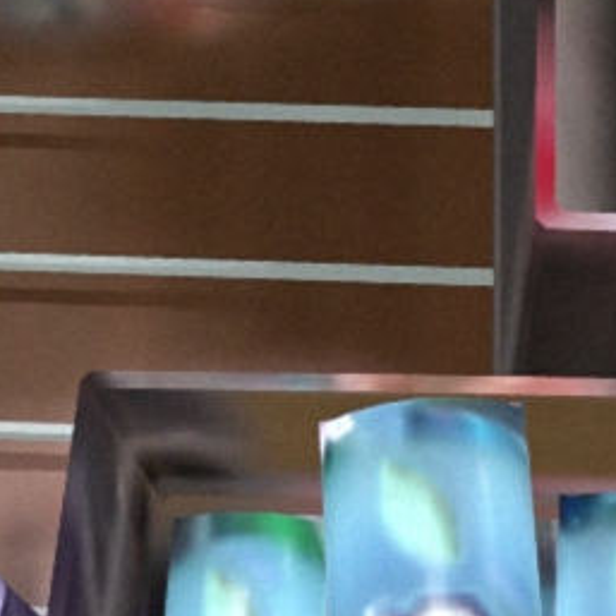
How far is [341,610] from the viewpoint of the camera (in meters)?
0.163

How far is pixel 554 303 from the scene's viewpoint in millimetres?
181

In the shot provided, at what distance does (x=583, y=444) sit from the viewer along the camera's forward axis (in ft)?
0.626

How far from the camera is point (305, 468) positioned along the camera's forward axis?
0.206m

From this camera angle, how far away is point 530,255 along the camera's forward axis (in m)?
0.175

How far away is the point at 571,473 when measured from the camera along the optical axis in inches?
7.94

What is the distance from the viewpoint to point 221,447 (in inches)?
7.84

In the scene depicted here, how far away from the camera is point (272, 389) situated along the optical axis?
178 millimetres

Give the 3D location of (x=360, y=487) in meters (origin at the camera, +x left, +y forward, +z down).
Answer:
(-0.005, 0.166, 0.017)

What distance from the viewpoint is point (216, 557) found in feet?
0.594
